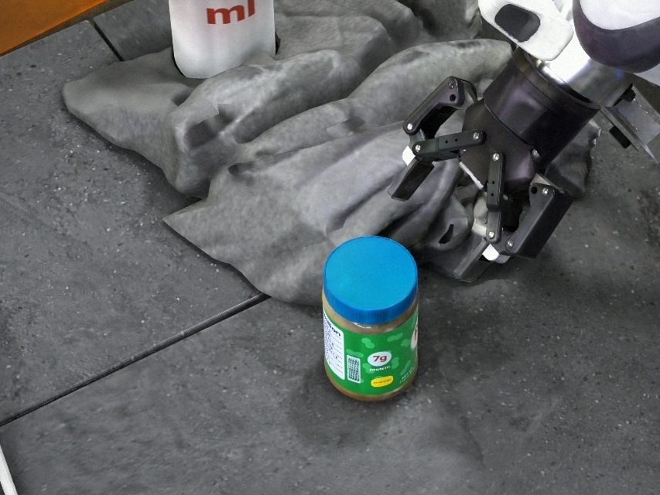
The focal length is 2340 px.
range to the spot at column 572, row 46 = 1.68 m.
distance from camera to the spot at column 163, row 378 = 1.88 m.
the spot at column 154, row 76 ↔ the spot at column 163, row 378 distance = 0.31 m.
